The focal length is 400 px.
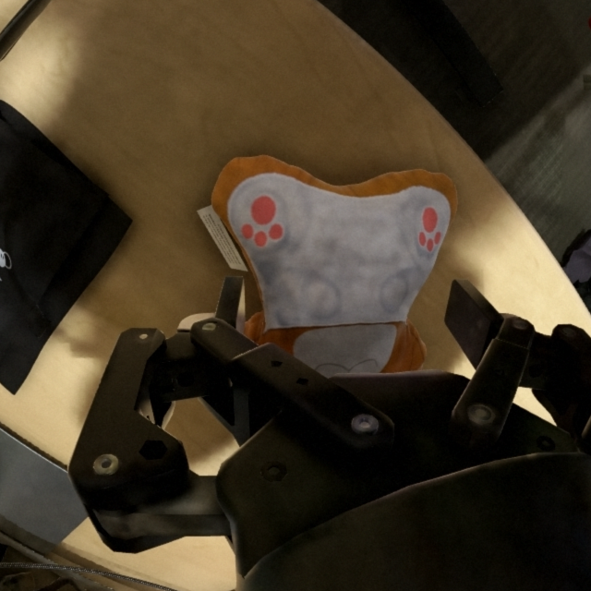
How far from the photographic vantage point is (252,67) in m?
0.158

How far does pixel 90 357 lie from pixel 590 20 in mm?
574

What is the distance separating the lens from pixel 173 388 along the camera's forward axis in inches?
4.49

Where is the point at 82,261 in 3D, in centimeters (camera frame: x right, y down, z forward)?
(-11.0, -1.6, 18.7)

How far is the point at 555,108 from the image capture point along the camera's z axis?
34.08 inches

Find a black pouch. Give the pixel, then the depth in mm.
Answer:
[25,269], 175 mm

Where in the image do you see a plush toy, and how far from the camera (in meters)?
(374, 231), 0.143 meters

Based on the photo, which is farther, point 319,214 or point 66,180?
point 66,180

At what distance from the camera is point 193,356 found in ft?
0.362

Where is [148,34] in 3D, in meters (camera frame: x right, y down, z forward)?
(-0.066, -0.117, 0.146)

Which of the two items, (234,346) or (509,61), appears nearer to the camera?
(234,346)

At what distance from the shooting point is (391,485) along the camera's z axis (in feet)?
0.225

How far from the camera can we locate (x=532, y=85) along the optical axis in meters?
0.837

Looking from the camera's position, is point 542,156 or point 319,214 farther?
point 542,156

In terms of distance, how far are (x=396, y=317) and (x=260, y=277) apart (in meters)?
0.055

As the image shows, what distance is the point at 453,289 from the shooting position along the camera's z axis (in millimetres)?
158

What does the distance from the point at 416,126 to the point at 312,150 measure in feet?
0.171

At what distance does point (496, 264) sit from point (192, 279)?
0.552 ft

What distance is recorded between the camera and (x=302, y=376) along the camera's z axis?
88mm
